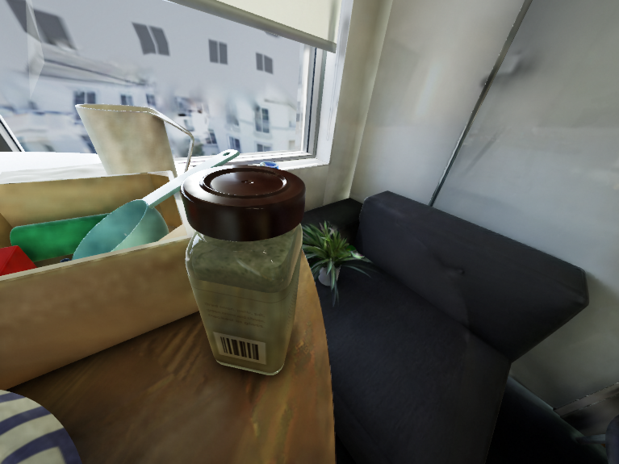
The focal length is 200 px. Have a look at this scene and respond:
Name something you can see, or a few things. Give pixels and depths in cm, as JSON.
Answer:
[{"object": "potted plant", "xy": [328, 255], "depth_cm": 97.4}, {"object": "cream cylindrical container", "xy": [111, 135], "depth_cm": 22.7}]

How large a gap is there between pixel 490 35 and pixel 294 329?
4.312 ft

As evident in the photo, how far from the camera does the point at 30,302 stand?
3.39 inches

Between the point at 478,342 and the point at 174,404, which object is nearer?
the point at 174,404

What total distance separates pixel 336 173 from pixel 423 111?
1.886ft

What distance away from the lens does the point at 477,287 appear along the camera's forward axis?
2.770ft

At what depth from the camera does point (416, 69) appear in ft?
3.35

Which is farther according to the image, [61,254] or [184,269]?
[61,254]

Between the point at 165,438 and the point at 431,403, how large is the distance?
35.03 inches

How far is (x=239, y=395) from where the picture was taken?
0.348 feet

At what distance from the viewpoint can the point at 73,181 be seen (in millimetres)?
163

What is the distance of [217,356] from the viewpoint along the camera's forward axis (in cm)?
10.9

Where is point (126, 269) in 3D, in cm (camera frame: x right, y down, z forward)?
(-9.3, 1.9, 10.1)

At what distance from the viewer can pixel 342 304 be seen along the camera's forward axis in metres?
0.95

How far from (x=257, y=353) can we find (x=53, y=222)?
199 mm

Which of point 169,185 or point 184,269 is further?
point 169,185

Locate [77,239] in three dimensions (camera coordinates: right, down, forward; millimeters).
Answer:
(-187, 6, 161)

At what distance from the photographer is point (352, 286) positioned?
3.438 ft
